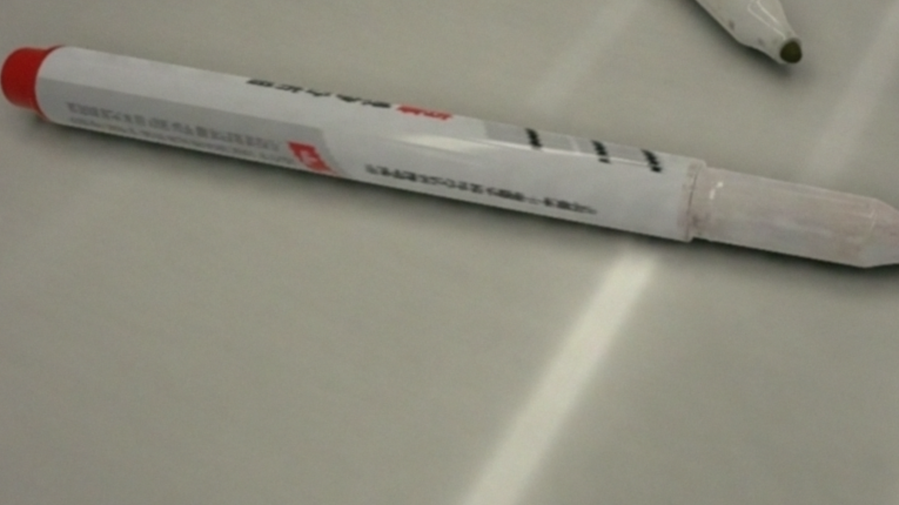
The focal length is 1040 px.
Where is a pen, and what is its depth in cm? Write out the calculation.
Pixel: (254, 123)
Edges: (495, 205), (510, 125)
Span in the image = √((510 - 495)² + (205 - 125)²) = 81 px
True span ≈ 1.0 cm
Distance = focal length · true span / span in the image = 1040 · 1.0 / 81 = 12.8 cm
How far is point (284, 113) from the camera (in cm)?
13.4
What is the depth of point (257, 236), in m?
0.133
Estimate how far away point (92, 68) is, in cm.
14.2
